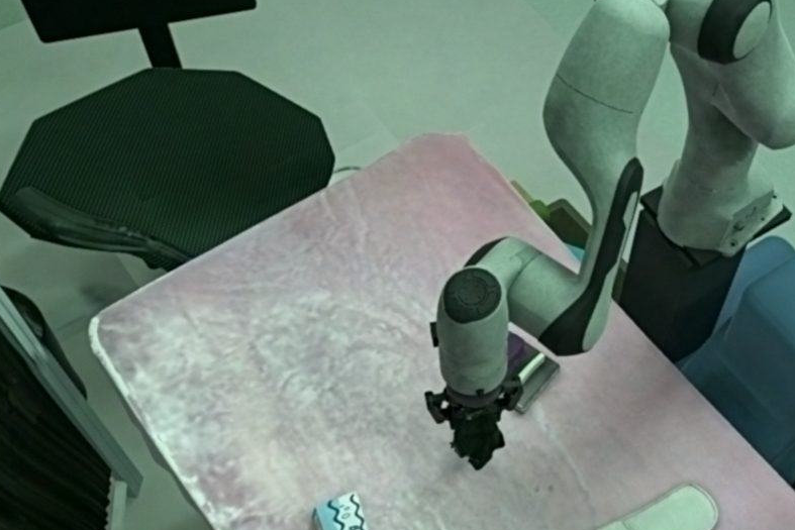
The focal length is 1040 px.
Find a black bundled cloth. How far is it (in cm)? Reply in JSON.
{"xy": [469, 435], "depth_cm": 146.4}
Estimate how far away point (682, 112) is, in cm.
289.2
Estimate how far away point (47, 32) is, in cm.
209.3
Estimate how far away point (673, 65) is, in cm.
297.5
